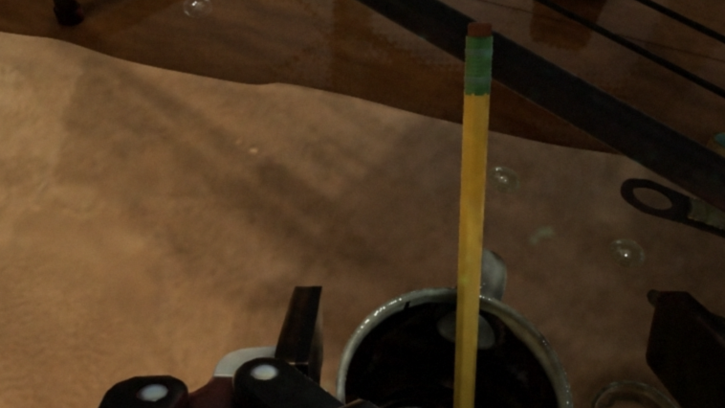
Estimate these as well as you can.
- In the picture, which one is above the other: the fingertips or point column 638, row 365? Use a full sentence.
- The fingertips appear above point column 638, row 365 in the picture.
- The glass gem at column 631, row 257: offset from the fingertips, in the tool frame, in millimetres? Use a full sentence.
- It's 111 millimeters to the right, 47 millimeters down and 149 millimeters forward.
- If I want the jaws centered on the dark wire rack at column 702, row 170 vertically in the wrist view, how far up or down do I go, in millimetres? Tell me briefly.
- Roughly 32 millimeters up.
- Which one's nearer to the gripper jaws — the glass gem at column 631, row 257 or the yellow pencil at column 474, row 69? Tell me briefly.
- I'd say the yellow pencil.
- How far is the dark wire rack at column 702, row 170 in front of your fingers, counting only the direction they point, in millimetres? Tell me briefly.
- Looks like 21 millimeters.
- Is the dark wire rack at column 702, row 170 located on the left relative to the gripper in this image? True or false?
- false
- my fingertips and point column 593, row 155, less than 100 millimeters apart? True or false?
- false
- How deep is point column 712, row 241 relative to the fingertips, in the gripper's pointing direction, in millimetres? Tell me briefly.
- Close to 168 millimeters.
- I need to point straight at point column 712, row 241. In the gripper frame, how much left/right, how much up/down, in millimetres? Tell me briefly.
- Go 165 millimeters to the right and 45 millimeters down.
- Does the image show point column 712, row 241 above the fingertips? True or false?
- True.
